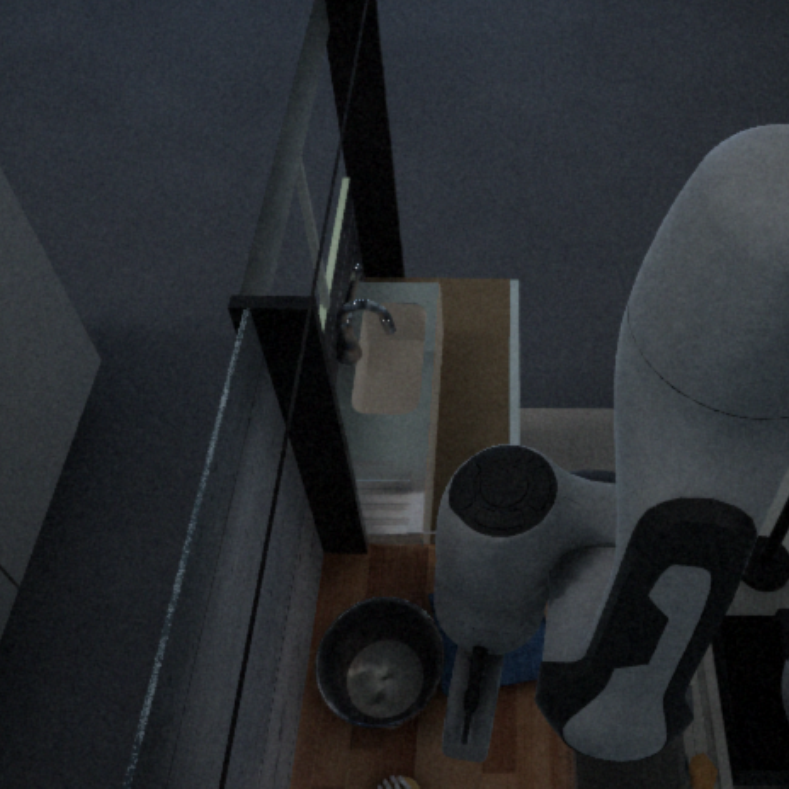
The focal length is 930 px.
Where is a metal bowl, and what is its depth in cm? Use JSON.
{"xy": [385, 641], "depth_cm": 89.3}
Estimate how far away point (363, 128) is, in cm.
111.0
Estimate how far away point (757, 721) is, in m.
0.849
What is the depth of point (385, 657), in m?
0.883
